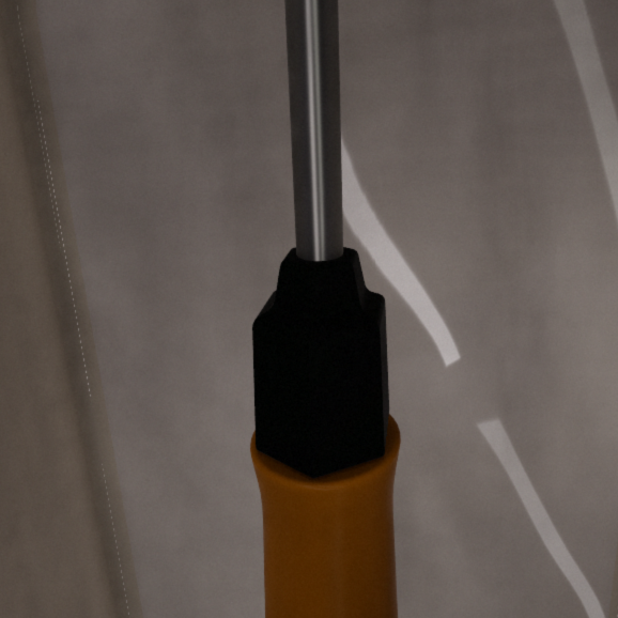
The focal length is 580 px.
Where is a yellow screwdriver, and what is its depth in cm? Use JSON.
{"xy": [315, 477], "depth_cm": 5.6}
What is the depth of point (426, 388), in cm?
18.7
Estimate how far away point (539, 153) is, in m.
0.166
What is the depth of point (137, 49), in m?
0.158
